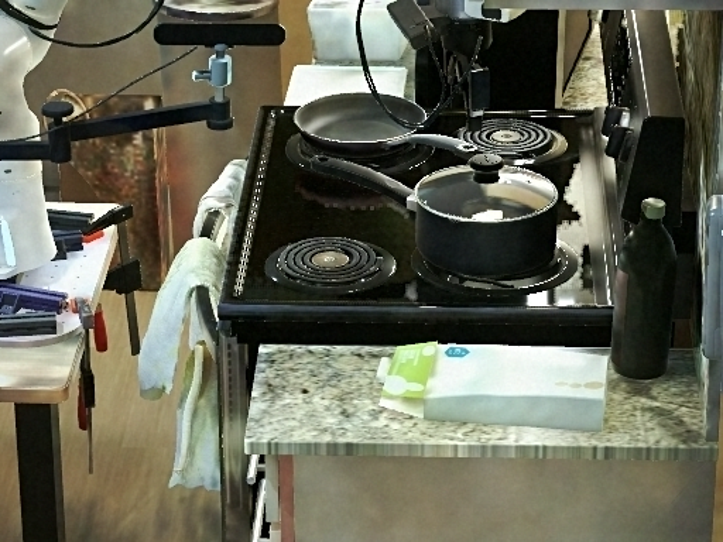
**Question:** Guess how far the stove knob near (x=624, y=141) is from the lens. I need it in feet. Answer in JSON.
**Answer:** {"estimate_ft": 11.5}

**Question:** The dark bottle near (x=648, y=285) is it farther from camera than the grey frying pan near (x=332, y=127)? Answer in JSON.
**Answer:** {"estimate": false}

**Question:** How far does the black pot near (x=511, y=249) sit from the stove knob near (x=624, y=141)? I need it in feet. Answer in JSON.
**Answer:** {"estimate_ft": 0.8}

